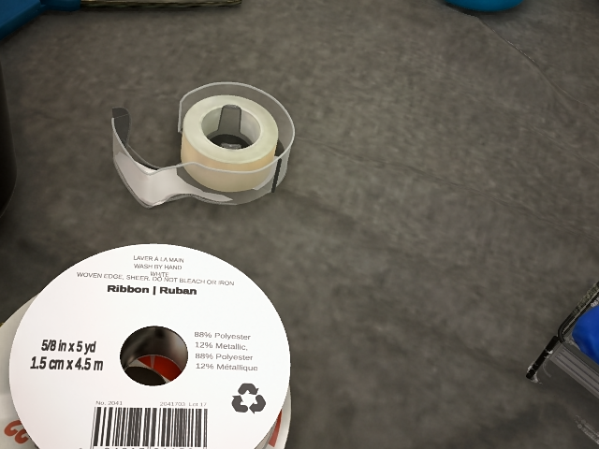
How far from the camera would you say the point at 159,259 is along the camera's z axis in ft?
0.851

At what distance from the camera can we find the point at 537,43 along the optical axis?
0.483 metres

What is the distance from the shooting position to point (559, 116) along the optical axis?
17.42 inches

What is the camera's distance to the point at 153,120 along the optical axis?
0.388 metres

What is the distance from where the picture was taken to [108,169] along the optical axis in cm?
36.5

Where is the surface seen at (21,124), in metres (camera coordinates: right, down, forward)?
(-0.128, -0.046, 0.369)

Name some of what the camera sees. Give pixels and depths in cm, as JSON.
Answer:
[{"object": "small white tape roll", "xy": [205, 175], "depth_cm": 34.9}, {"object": "white spool", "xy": [90, 303], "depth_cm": 24.6}]

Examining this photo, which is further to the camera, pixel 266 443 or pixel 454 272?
pixel 454 272

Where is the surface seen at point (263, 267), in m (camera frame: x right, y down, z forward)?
(-0.015, 0.019, 0.345)

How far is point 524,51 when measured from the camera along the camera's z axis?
0.474 meters

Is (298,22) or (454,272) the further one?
(298,22)

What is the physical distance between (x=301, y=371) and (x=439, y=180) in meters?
0.130

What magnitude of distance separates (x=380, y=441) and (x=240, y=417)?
9.4 cm

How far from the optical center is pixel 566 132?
1.433 ft

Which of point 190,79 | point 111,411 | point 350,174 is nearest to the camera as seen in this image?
point 111,411

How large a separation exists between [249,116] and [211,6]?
0.107 meters

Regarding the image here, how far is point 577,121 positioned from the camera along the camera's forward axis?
1.453ft

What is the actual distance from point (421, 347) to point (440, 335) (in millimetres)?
12
